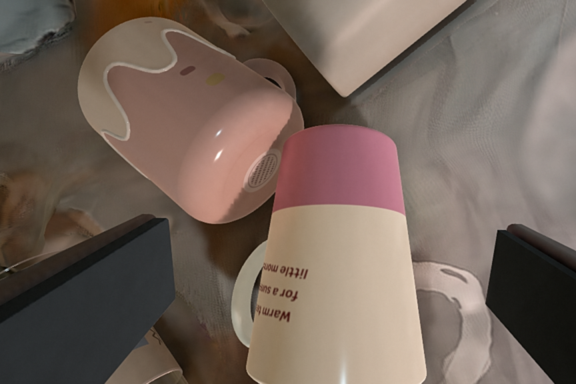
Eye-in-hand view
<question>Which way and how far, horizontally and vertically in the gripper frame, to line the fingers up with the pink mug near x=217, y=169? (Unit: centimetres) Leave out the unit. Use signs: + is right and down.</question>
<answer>[-4.9, -1.4]</answer>
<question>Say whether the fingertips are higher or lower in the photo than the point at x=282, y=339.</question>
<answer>higher</answer>
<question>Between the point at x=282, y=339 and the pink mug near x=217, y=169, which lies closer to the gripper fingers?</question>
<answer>point at x=282, y=339</answer>
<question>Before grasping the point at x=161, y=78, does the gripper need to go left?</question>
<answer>yep</answer>
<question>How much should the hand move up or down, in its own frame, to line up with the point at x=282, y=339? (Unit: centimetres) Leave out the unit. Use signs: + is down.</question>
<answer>4.5</answer>
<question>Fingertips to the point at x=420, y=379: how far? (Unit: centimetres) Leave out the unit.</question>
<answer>7.8</answer>
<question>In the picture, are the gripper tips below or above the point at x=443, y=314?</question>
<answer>above</answer>
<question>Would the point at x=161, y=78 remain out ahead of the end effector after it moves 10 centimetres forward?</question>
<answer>nope</answer>
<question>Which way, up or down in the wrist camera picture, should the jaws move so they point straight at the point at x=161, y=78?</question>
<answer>up</answer>
